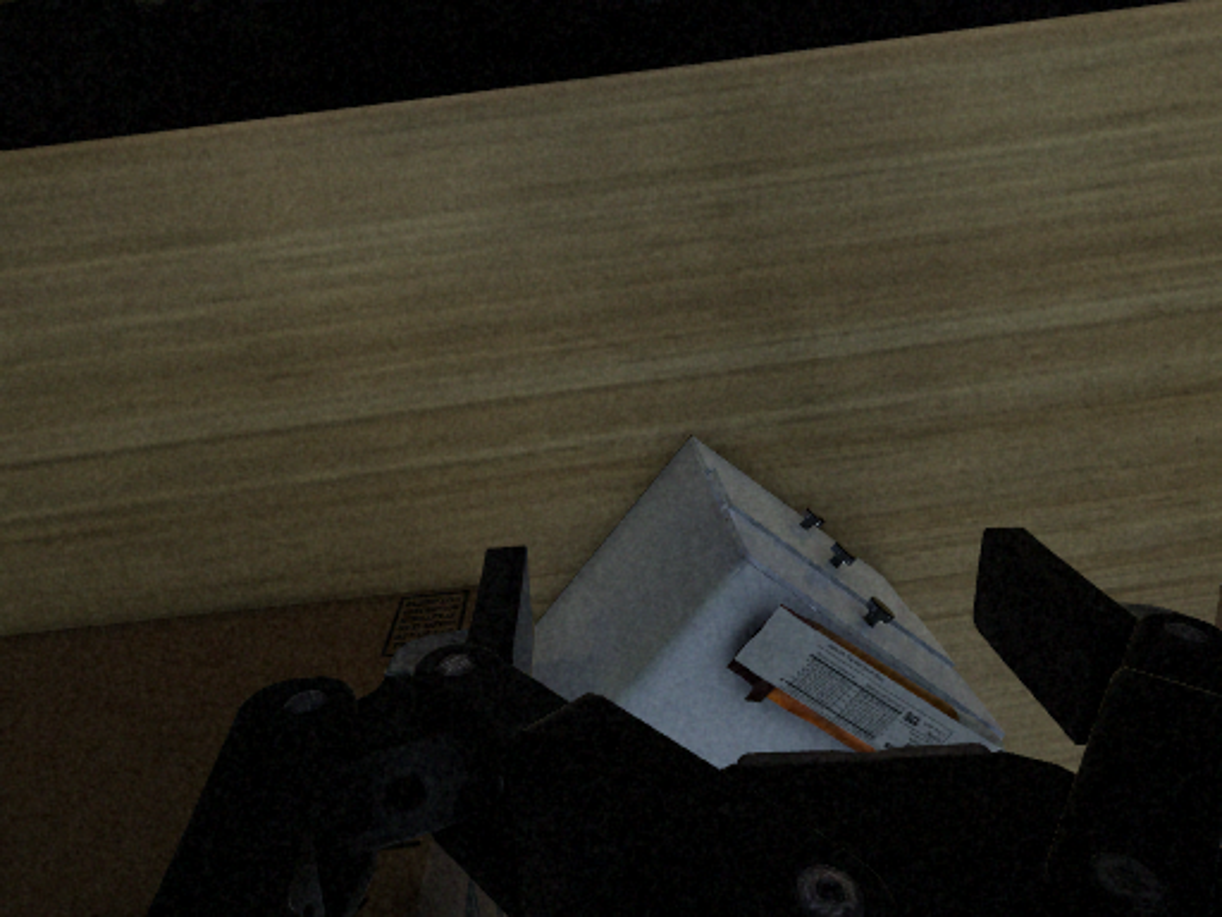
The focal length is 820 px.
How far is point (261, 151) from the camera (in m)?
0.430
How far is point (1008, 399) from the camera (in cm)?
50.0
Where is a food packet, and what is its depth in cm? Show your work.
Location: (822, 672)
Opposite edges: (847, 747), (887, 666)
Apparent size = sqrt((887 - 847)**2 + (747 - 666)**2) = 90 px
True size ~ 4.1 cm
Distance = focal length * true size / apparent size = 820 * 4.1 / 90 = 37.4 cm
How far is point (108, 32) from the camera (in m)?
1.114
